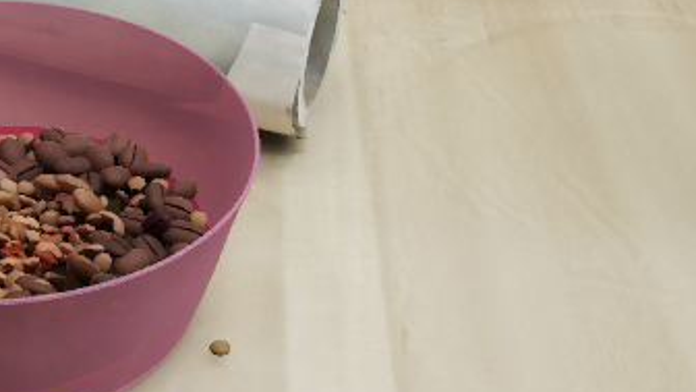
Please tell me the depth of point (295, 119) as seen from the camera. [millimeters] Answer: 352
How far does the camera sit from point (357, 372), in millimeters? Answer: 285
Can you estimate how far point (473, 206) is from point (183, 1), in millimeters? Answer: 103
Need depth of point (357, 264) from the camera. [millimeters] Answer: 319
